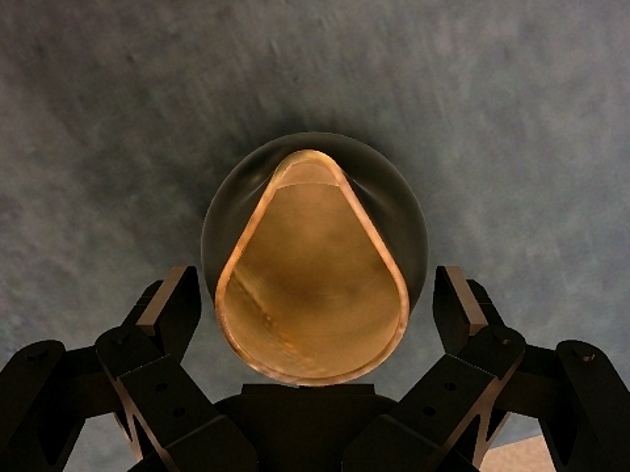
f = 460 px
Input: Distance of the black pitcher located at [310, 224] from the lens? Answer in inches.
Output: Approx. 8 inches
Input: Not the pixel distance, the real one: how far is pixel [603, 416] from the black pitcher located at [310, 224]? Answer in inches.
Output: Approx. 5 inches
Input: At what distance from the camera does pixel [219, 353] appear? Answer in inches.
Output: Approx. 10 inches
